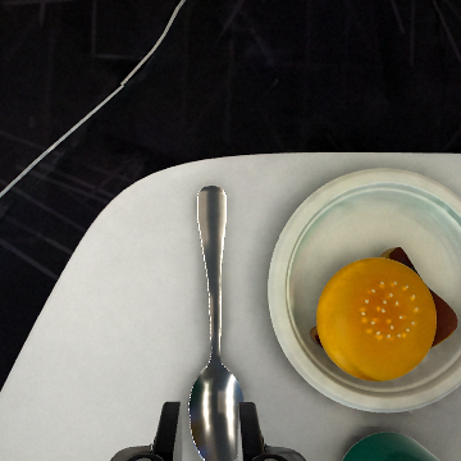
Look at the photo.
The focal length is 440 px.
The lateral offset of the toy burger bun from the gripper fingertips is 11 centimeters right.
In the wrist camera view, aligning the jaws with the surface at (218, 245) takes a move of 0 centimeters right and 6 centimeters up.
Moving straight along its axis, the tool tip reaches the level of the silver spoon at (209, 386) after 11 centimeters.
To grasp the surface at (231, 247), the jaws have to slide right.
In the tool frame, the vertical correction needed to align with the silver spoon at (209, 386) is 3 centimeters down.
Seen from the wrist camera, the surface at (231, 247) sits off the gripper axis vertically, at 6 centimeters up.
